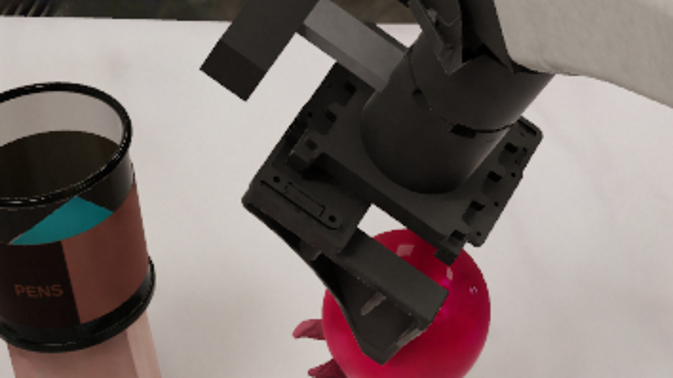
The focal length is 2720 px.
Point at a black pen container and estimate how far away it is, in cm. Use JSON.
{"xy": [50, 145], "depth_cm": 133.7}
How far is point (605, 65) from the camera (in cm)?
101.4
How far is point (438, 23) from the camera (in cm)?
110.4
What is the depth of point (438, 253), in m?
1.210
